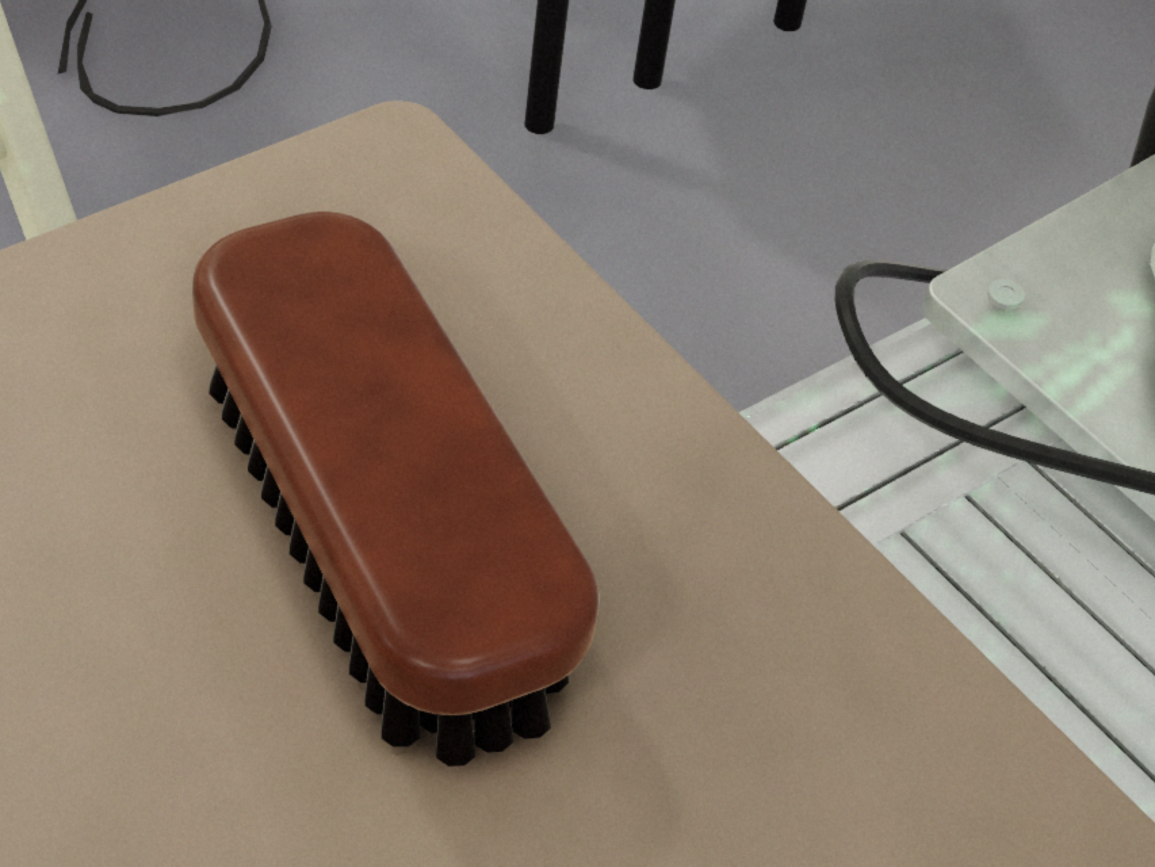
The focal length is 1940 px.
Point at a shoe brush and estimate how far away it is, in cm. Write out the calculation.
Pixel: (398, 432)
Edges: (268, 222), (529, 738)
Size in the image = √((529 - 268)² + (738 - 222)²) = 578 px
Actual size ≈ 13.8 cm
Depth = focal length × actual size / size in the image = 1940 × 13.8 / 578 = 46.3 cm
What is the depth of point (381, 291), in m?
0.45
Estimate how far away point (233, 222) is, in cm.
52.2
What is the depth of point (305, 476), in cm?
41.4
